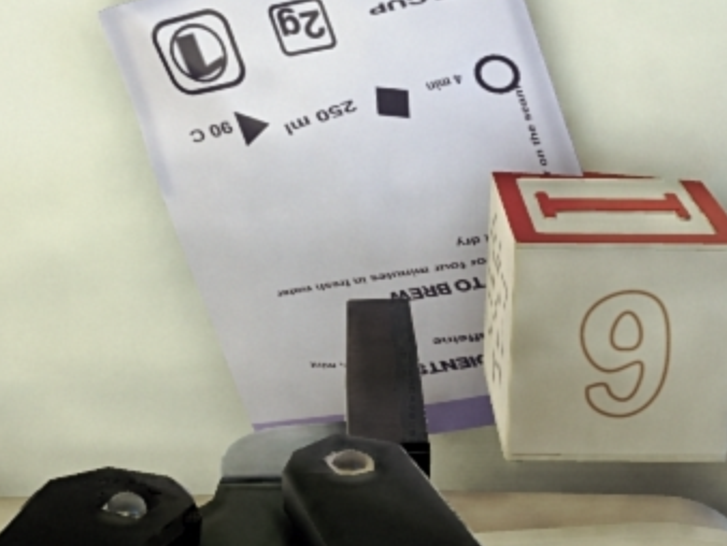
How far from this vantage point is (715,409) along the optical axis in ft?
0.619

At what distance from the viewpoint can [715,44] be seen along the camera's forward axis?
0.195m

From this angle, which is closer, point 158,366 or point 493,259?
point 493,259

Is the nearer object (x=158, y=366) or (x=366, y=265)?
(x=366, y=265)

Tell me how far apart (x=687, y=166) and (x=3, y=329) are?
115 millimetres

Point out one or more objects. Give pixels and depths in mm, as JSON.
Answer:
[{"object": "wooden letter cube", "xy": [639, 256], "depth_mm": 181}]

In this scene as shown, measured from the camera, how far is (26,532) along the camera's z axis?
114mm

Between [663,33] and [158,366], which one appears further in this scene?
[158,366]

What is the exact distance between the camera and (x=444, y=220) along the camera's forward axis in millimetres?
211

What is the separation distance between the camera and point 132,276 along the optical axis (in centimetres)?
23.3

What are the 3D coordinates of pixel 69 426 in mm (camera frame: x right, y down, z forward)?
(-50, 26, 250)

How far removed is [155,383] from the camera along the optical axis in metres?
0.241

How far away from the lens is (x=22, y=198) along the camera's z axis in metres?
0.232

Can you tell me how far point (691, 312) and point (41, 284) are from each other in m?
0.108

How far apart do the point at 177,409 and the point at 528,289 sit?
8.2 centimetres

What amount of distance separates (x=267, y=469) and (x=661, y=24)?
3.66 inches

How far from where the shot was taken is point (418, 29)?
19.9 cm

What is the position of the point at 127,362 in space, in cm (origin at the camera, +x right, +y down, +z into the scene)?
(-3.8, 1.5, 24.1)
